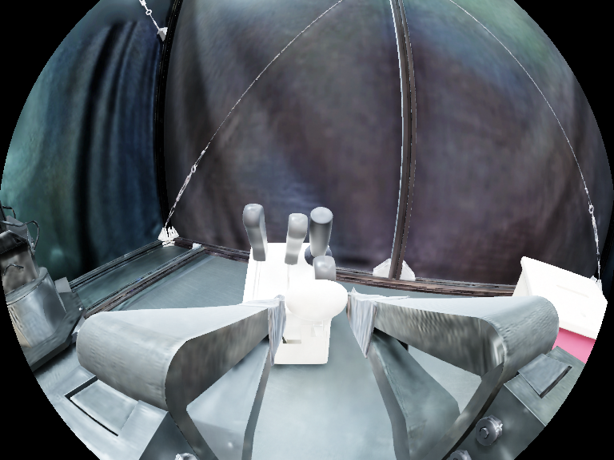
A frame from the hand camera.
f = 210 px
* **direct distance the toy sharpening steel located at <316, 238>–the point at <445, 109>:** 30 centimeters
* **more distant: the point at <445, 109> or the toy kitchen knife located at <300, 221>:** the point at <445, 109>
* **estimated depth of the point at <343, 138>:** 32 centimeters
